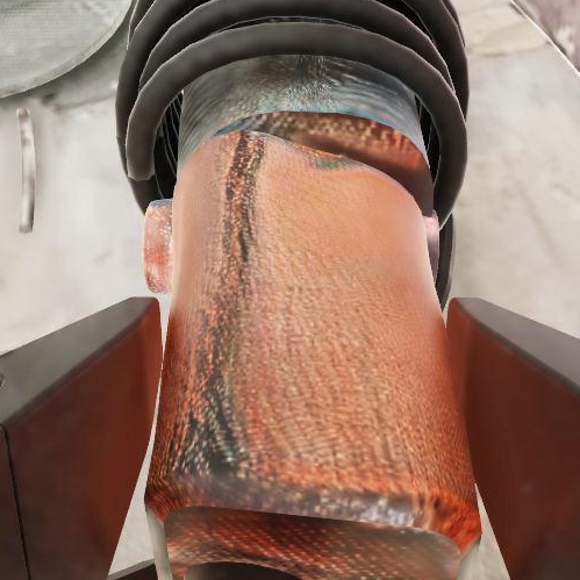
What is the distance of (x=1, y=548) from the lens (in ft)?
0.21

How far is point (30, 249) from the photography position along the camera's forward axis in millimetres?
237

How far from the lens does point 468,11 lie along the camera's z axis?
31.2 centimetres

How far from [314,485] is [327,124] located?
71mm

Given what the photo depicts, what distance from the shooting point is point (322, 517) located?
8.1 cm

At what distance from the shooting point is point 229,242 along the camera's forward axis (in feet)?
0.37

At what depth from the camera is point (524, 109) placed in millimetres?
281

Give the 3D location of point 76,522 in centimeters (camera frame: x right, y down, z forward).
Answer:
(-2.2, 2.4, 8.1)

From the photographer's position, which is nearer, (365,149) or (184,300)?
(184,300)

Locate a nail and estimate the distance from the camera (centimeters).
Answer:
(22, 119), 26.0 centimeters

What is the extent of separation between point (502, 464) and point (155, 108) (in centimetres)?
9.5

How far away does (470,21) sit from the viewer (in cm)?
30.8

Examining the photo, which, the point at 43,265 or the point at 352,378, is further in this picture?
the point at 43,265

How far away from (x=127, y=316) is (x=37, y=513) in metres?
0.03

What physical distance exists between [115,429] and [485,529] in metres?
0.14

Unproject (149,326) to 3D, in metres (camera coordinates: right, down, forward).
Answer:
(-0.019, 0.005, 0.106)

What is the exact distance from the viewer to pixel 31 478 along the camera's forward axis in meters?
0.07

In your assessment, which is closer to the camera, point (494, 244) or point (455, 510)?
point (455, 510)
